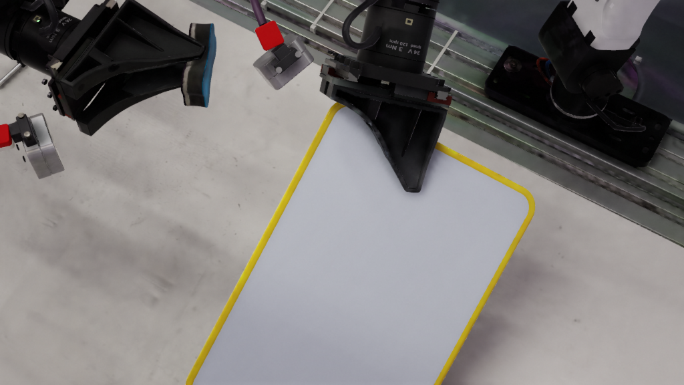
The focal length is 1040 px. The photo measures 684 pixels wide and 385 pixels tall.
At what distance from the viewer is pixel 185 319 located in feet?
3.404

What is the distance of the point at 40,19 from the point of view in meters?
0.903

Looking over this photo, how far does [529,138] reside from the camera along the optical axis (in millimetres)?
1169

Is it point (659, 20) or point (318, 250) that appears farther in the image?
point (659, 20)

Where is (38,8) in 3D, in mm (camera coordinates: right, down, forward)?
(-266, -161, 910)

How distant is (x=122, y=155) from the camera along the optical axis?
113.2 cm

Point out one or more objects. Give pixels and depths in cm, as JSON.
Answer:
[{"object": "bone-shaped eraser", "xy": [198, 79], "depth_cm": 88.4}]

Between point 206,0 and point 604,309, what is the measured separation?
0.595 m

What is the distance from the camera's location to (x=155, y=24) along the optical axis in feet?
2.977

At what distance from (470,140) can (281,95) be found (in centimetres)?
21.9

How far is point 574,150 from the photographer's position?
115.2cm

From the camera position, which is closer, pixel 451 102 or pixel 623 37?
pixel 623 37

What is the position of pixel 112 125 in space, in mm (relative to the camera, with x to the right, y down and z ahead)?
(-254, -74, 1152)

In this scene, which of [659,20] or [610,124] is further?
[659,20]

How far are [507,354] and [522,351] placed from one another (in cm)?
1.6

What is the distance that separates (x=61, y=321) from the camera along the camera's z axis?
40.76 inches

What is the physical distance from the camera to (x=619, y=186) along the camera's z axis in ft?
3.738

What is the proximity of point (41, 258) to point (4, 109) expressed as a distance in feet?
0.646
